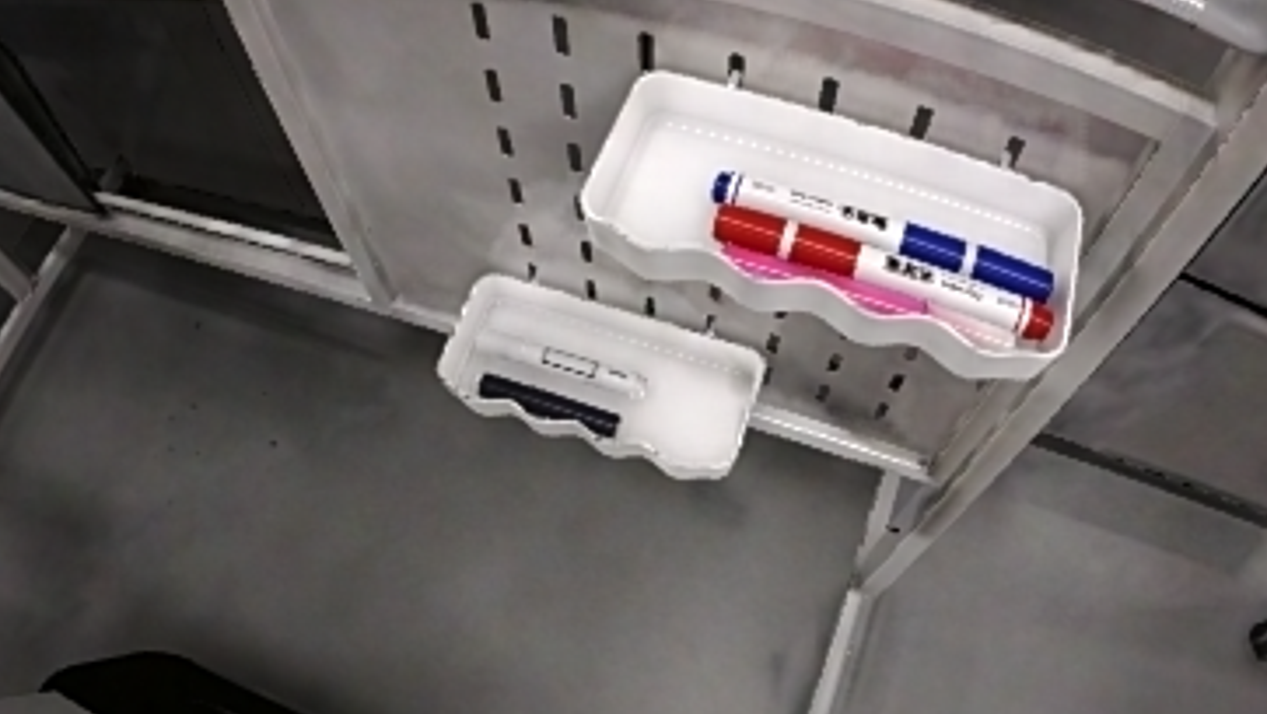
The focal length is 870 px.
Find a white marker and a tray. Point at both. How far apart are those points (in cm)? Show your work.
White marker: pixel (495, 337), depth ≈ 55.7 cm
Tray: pixel (701, 411), depth ≈ 55.8 cm
Gap across the image ≈ 14.2 cm
Depth gap = 55.8 - 55.7 = 0.1 cm
Straight-line distance = sqrt(gap across the image^2 + depth gap^2) = sqrt(14.2^2 + 0.1^2) = 14.2 cm
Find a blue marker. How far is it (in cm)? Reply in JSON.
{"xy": [740, 187], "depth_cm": 34.4}
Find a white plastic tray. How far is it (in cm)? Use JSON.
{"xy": [621, 194], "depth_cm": 36.2}
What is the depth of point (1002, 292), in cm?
32.8
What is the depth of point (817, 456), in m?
1.02
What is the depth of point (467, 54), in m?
0.38
